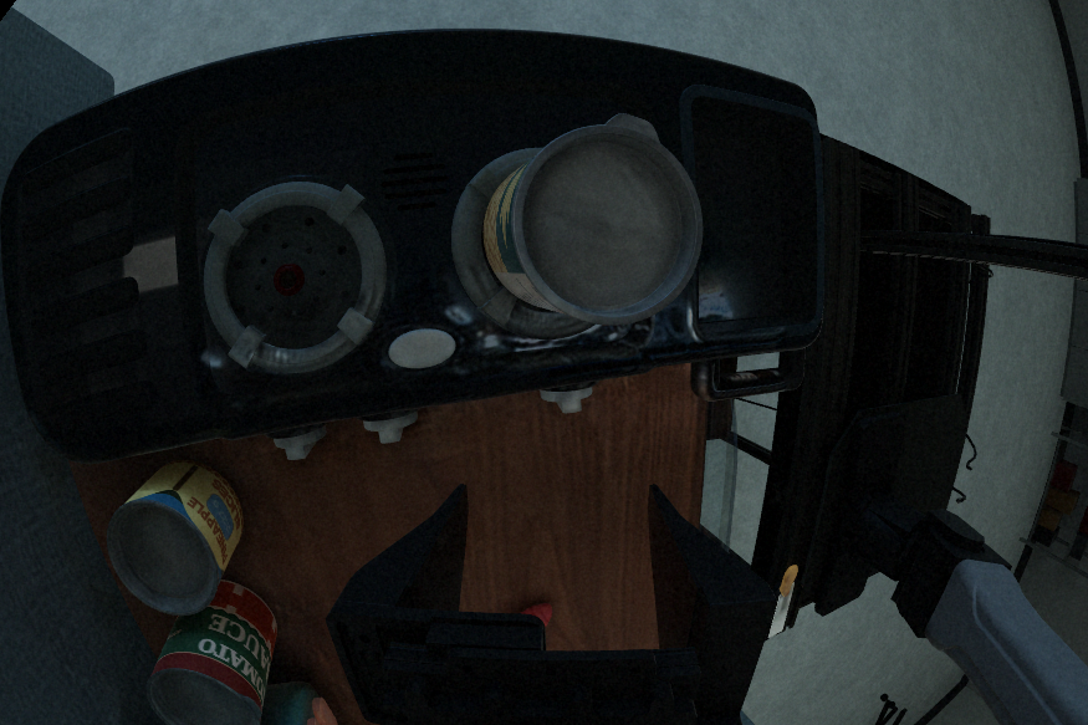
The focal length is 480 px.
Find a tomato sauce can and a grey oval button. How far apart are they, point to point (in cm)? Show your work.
Tomato sauce can: at (198, 638), depth ≈ 18.1 cm
Grey oval button: at (419, 355), depth ≈ 19.5 cm
Difference across the image ≈ 18.9 cm
Depth difference = 19.5 − 18.1 = 1.4 cm
Total distance = √(difference across the image² + depth difference²) = √(18.9² + 1.4²) = 19.0 cm
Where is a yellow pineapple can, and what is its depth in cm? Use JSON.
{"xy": [221, 529], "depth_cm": 19.4}
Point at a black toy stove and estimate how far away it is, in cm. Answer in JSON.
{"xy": [325, 220], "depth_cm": 16.6}
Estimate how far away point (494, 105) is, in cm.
17.4
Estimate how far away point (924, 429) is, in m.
0.397
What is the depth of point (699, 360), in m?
0.249
